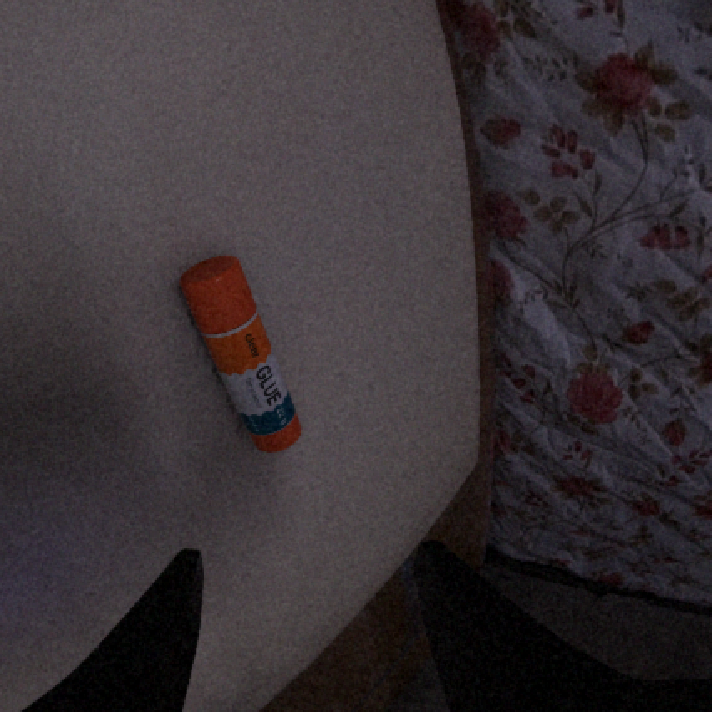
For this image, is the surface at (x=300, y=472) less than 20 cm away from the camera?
no
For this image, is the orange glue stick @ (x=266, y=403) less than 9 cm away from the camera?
no
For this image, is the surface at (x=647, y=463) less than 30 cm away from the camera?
no
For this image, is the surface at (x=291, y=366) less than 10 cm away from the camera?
no
